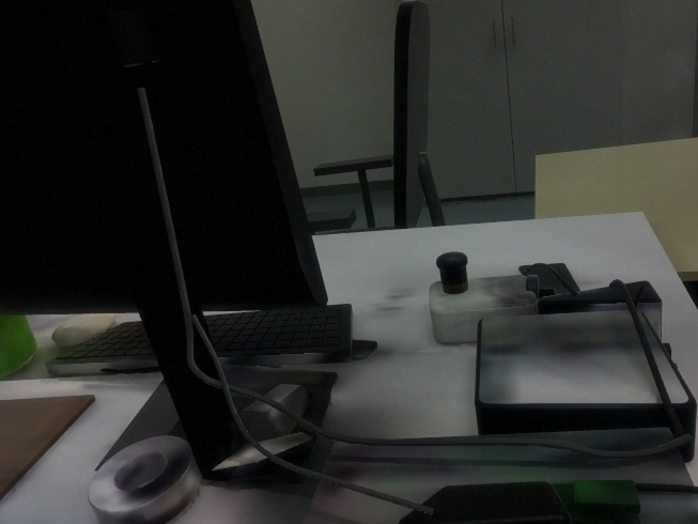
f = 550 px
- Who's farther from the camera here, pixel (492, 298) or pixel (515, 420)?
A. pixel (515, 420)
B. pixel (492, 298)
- B
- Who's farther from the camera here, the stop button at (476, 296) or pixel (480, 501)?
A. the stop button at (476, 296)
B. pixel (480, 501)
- A
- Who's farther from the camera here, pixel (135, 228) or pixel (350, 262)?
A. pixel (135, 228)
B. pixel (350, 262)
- B
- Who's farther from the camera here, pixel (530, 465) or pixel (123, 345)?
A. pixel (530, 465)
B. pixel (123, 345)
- B
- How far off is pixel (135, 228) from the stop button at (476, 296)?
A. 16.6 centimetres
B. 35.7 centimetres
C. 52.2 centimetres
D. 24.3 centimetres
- B
